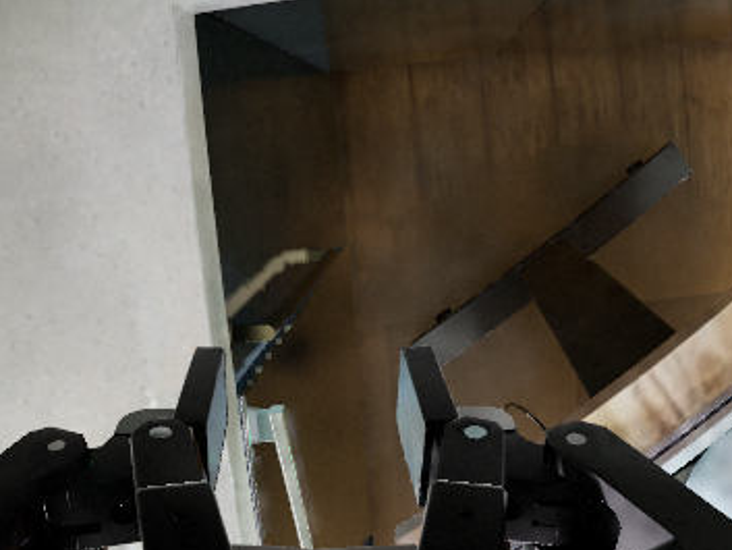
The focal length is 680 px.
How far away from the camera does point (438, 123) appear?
1259 millimetres

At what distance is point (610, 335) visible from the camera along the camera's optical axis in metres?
0.741

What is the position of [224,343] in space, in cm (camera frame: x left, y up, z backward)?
(9.3, -4.6, -44.3)

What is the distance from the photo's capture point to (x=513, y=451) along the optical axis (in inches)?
4.89

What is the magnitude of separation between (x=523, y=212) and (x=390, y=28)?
2.216 ft

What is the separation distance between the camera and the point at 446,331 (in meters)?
1.282

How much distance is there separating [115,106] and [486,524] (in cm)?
36.9

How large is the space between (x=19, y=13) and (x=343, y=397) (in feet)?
2.458

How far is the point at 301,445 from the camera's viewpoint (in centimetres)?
68.5

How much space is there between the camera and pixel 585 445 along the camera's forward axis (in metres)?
0.116

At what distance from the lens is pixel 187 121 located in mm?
391

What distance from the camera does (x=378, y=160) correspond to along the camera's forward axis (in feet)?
4.214

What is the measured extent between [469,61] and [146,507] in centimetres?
123.9

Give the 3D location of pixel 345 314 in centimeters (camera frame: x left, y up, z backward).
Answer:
(3.3, -6.3, -108.4)

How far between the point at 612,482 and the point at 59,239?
0.392 metres

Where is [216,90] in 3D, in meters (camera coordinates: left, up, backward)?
(0.114, 0.141, -0.498)

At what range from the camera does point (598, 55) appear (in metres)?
1.202
